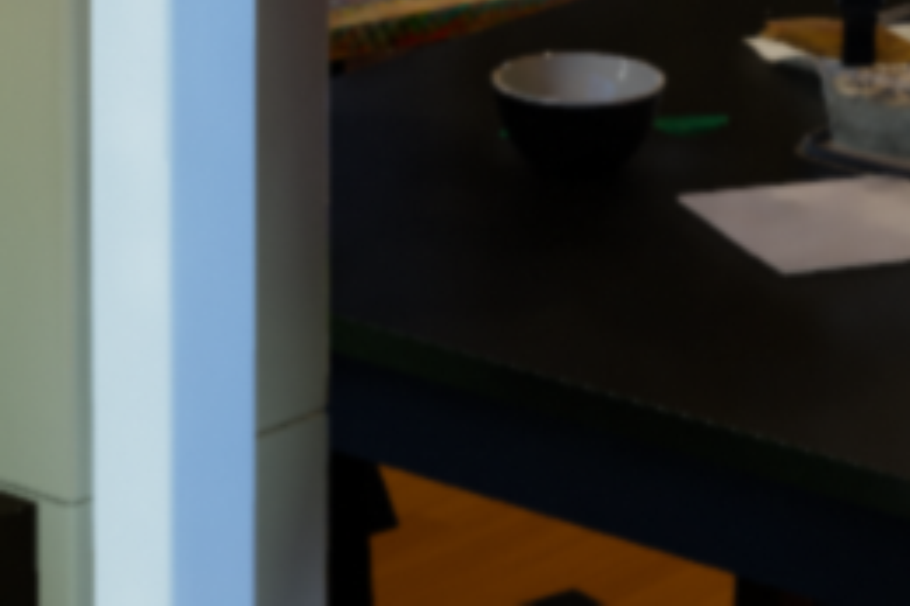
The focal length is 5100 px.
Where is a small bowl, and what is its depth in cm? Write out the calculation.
Location: (603, 103)
Endpoints: (501, 117), (654, 117)
Size in pixels = 654 − 501 = 153 px
Physical size ≈ 10.1 cm
Depth = focal length × physical size ÷ size in pixels = 5100 × 10.1 ÷ 153 = 336.7 cm
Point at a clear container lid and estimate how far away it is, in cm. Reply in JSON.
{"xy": [841, 159], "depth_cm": 344.3}
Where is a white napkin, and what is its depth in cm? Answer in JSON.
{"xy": [768, 211], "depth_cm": 333.3}
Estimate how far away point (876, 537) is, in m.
2.952
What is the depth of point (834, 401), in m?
3.006
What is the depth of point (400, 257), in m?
3.230
